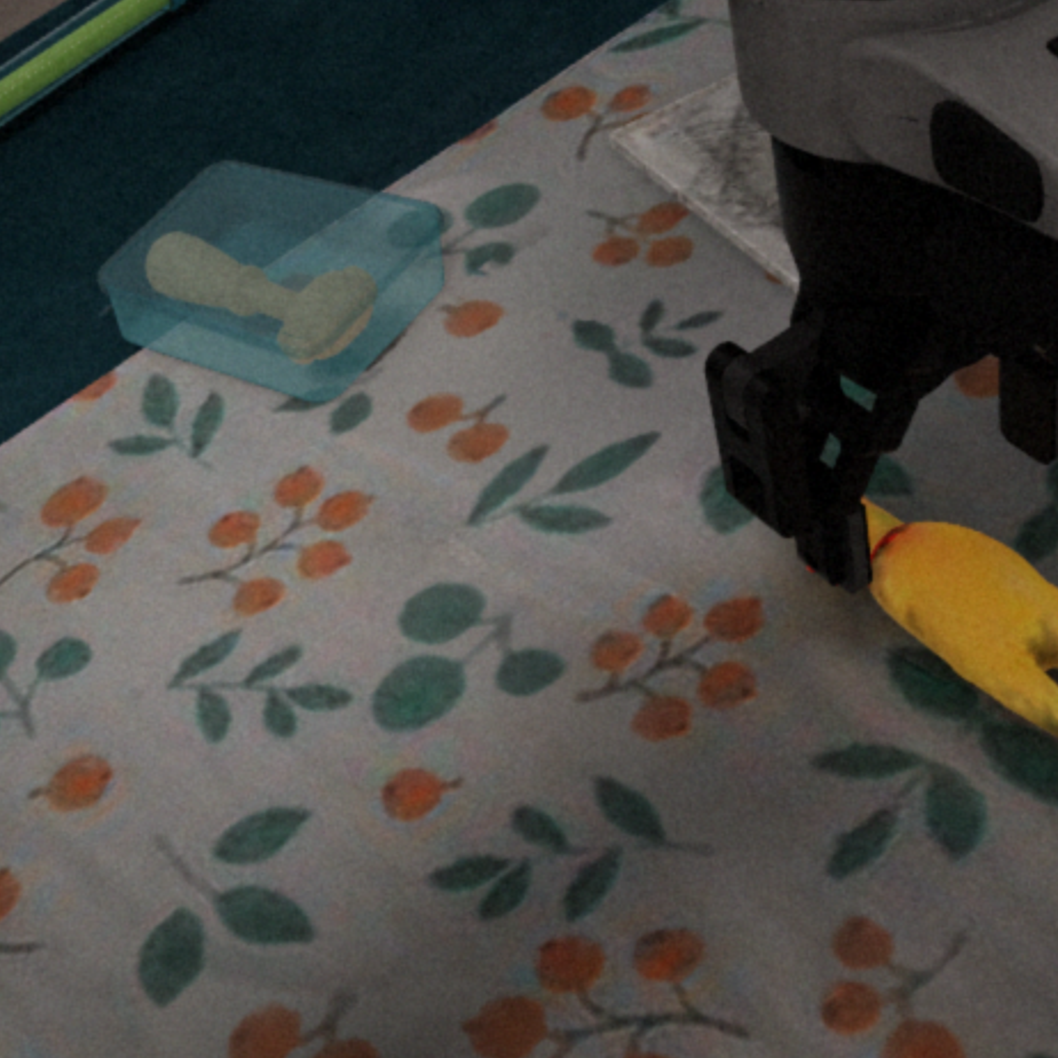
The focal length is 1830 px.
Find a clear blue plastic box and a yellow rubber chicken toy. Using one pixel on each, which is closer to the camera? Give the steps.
Clear blue plastic box: pixel (344, 360), depth ≈ 78.8 cm
Yellow rubber chicken toy: pixel (946, 573), depth ≈ 58.4 cm
Depths: 58.4 < 78.8
Closer to the camera: yellow rubber chicken toy
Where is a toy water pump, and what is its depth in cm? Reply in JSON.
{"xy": [127, 10], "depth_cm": 108.2}
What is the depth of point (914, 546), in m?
0.598
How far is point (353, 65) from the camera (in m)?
1.006
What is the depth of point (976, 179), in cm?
41.4
